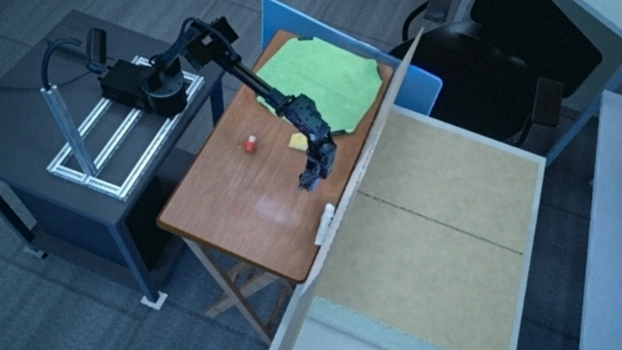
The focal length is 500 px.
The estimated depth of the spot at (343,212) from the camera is 0.92 m.
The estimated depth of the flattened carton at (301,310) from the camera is 0.84 m.
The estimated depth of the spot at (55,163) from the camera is 1.12 m.
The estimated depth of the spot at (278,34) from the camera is 1.35 m.
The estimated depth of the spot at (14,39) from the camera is 2.20 m.
